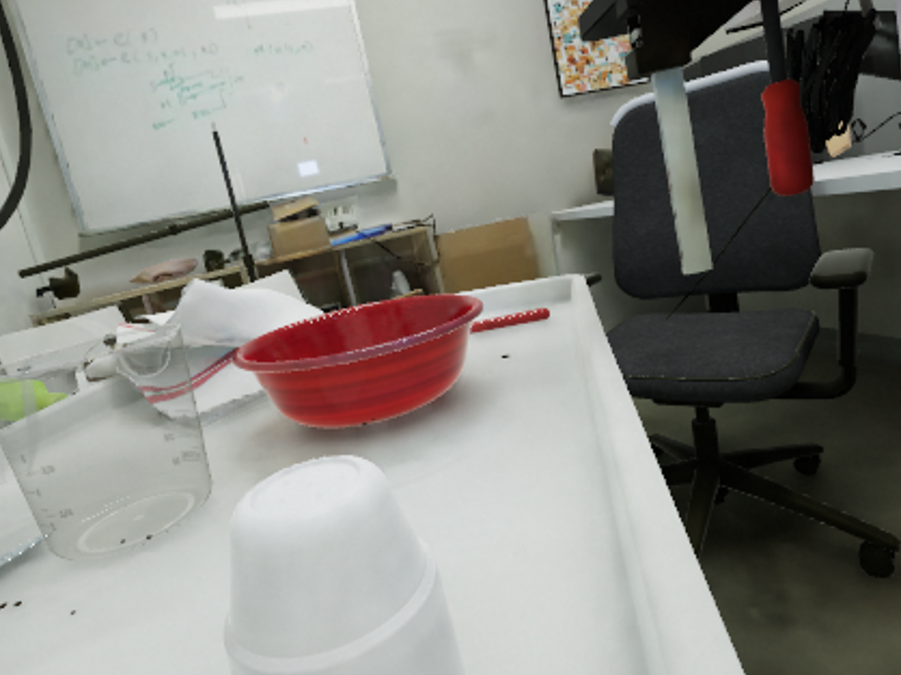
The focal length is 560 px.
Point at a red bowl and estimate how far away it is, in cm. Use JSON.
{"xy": [391, 346], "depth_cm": 29.2}
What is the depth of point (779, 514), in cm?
132.8
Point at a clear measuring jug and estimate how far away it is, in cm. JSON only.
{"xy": [136, 475], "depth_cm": 23.2}
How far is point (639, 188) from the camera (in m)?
1.484
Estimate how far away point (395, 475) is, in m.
0.260
